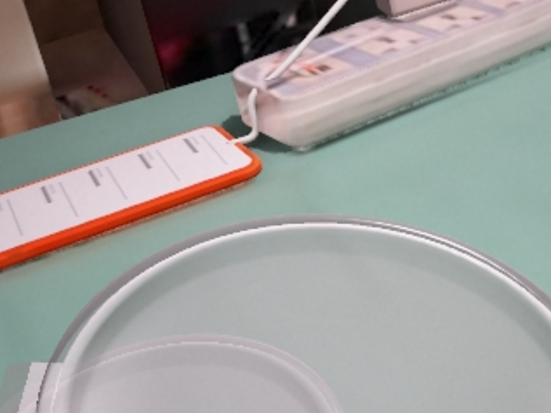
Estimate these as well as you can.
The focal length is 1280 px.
### Find the distance between the phone near column 150, row 176 and the camera. Answer in m.
0.648

### How far back from the lens is the point at column 308, row 113 (m)?
0.645

### I want to know how far the phone near column 150, row 176 is from the point at column 485, row 203. Answer in m.
0.179

### depth check: the point at column 485, row 203 vs the point at column 266, row 87, which is farther
point at column 266, row 87

